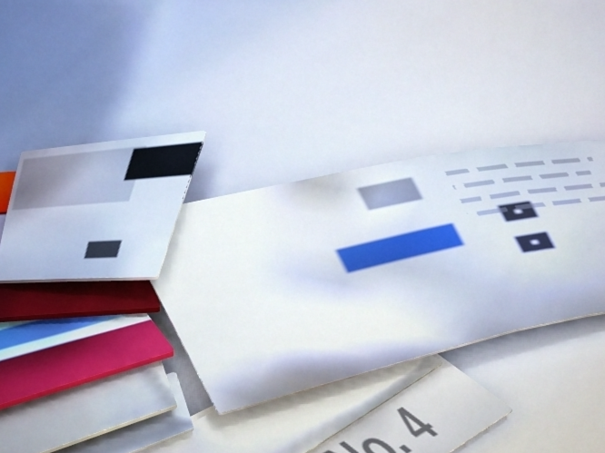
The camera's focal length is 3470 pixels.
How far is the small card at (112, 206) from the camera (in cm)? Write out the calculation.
Physical size ≈ 3.9 cm
Endpoints: (7, 209), (181, 205)
Size in pixels = √((181 - 7)² + (209 - 205)²) = 174 px
Depth = focal length · physical size / size in pixels = 3470 · 3.9 / 174 = 77.8 cm
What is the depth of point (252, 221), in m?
0.764
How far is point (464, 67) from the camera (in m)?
0.816
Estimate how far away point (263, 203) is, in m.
0.768
